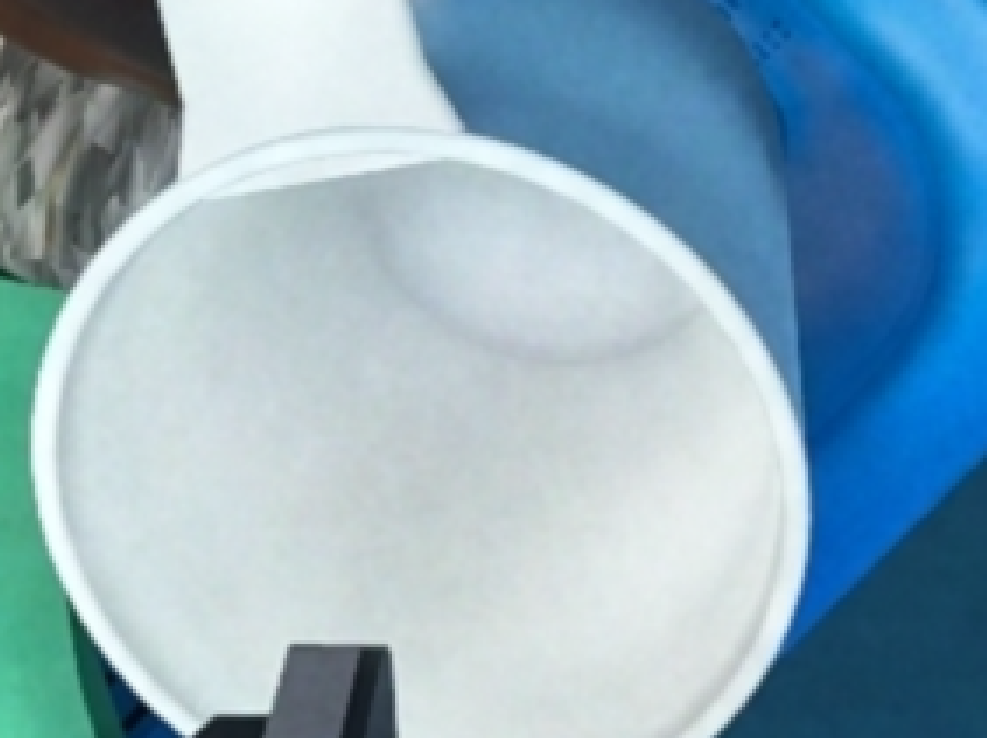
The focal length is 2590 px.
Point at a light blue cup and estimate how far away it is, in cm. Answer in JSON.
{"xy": [351, 358], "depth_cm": 34.2}
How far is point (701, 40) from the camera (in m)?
0.318
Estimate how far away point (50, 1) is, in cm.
29.8
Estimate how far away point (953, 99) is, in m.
0.294
